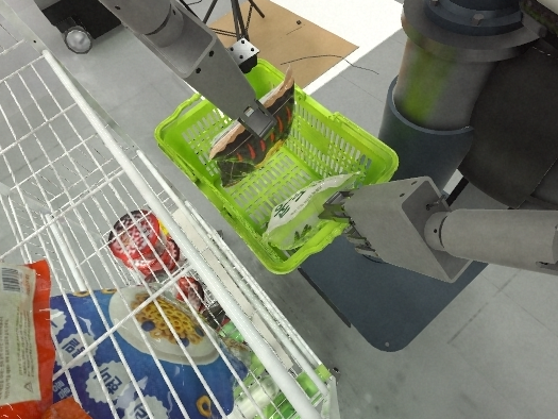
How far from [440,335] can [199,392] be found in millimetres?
970

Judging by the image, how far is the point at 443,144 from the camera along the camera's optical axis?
44.6cm

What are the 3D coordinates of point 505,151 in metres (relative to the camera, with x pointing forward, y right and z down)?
(0.407, 0.307, -0.078)

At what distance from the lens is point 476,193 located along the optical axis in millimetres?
759

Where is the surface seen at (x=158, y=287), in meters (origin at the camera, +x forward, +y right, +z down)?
(0.511, -0.208, 0.136)

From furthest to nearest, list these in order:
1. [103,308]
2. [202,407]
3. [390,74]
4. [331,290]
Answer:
1. [390,74]
2. [331,290]
3. [103,308]
4. [202,407]

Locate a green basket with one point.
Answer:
(214,194)

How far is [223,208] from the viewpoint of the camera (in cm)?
46.6

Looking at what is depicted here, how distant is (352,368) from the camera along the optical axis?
1.008 meters

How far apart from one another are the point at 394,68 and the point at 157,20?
5.542 ft

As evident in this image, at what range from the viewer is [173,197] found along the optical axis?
658 mm

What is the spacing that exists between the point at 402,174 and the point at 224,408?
0.456 m

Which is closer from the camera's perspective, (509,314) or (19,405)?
(19,405)

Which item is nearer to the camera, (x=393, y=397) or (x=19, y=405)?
(x=19, y=405)

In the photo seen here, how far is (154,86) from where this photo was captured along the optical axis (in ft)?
6.108

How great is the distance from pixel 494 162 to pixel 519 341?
0.861 metres

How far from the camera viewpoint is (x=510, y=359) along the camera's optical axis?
37.56 inches

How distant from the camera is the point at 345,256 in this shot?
94.2 centimetres
